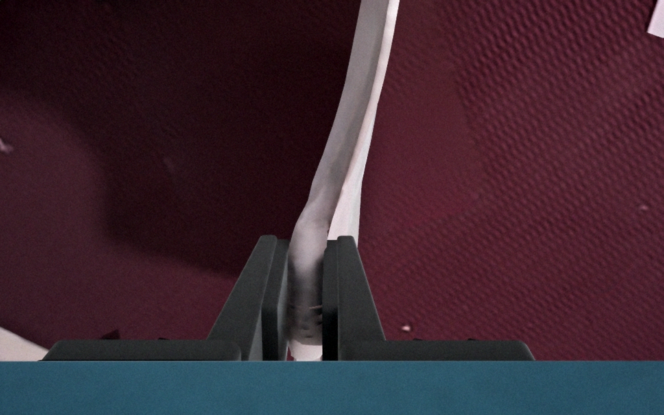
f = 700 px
3D dist the surface at <416, 72> to the surface at <181, 59> ... 9.6 cm.
viewer distance to the surface at <416, 72> ... 28.6 cm.
lens-to-surface at <533, 79> distance ... 28.6 cm.
sensor-to-surface at <181, 59> distance ... 28.5 cm.
the surface at <29, 109> depth (from camera) ... 29.1 cm.
